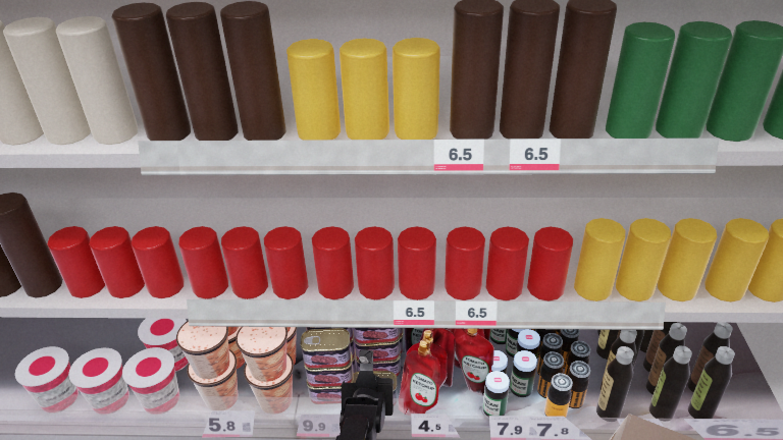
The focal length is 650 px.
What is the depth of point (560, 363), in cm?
133.9
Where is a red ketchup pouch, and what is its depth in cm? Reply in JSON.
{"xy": [426, 394], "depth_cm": 131.7}
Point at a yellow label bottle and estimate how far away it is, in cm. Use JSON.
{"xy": [560, 402], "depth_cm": 130.6}
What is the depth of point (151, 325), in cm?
144.6
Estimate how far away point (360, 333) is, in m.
1.352
